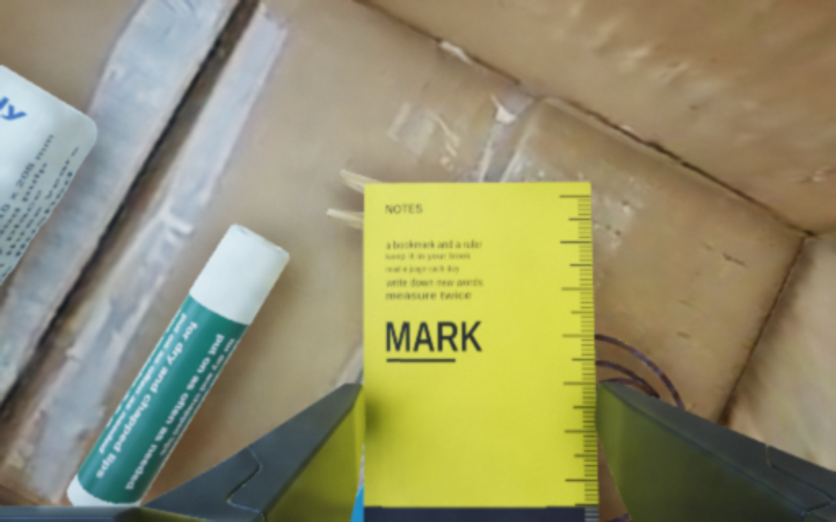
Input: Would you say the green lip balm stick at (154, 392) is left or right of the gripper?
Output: The answer is left.
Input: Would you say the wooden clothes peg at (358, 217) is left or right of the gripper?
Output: The answer is left.
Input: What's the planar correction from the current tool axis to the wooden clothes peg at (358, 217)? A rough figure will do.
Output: It's 3 centimetres left and 4 centimetres up in the gripper's frame.
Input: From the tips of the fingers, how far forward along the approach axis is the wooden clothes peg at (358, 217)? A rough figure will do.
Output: About 3 centimetres, forward only.
